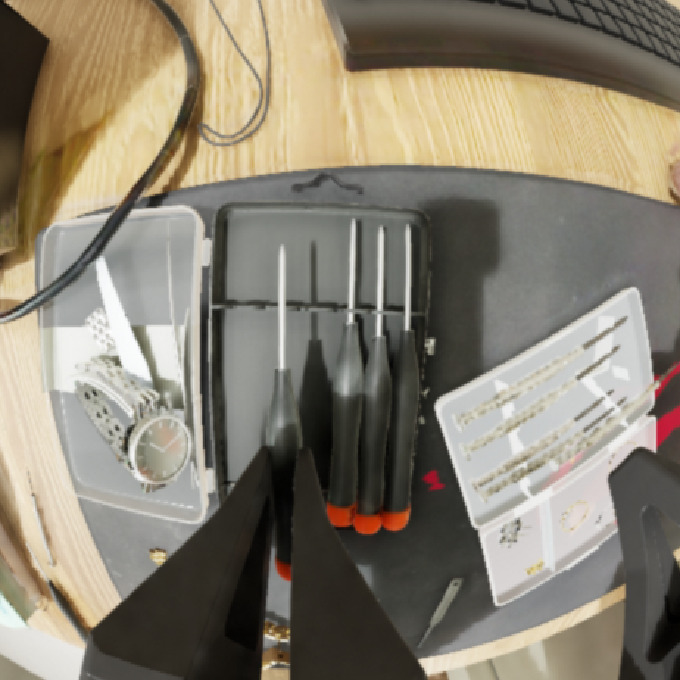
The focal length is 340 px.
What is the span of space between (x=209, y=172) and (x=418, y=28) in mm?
106

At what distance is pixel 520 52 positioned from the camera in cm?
10.0

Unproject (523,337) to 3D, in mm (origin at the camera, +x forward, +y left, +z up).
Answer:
(125, -74, 1)

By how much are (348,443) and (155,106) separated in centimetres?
16.1

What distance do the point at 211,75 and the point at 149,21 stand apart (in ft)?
0.220

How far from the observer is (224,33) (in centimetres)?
10.8

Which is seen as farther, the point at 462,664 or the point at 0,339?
the point at 462,664

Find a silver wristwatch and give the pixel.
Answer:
[164,446]

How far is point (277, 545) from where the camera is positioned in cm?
9.9

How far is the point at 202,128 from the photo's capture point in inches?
4.47

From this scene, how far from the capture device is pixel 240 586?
7.7 cm

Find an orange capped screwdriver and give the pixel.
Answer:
(287, 418)

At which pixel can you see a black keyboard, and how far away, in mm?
[507, 22], 98 mm

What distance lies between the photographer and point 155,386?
0.119m

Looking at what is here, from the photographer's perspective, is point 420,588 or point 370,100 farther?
point 420,588

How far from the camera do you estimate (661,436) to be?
137mm

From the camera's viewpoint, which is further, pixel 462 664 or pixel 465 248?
pixel 462 664

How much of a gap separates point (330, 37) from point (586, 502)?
25.4 centimetres

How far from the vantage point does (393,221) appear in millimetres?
117

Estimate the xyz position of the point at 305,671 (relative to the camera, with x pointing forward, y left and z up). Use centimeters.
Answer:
(3.2, 0.4, -4.7)
